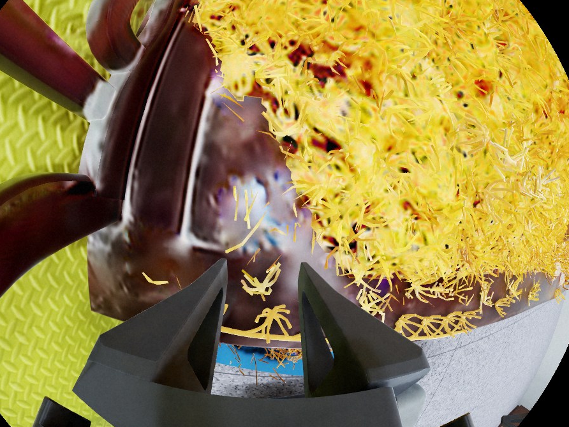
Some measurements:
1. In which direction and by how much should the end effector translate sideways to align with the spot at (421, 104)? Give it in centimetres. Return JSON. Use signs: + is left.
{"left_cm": -9}
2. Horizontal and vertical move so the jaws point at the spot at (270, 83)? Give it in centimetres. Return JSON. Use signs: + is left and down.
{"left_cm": 0, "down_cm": -9}
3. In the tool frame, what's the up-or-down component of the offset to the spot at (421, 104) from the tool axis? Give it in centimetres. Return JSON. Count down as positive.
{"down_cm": -9}
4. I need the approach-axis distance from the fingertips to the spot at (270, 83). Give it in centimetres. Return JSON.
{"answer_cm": 7}
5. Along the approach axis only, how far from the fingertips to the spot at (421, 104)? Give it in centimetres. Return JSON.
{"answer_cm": 3}
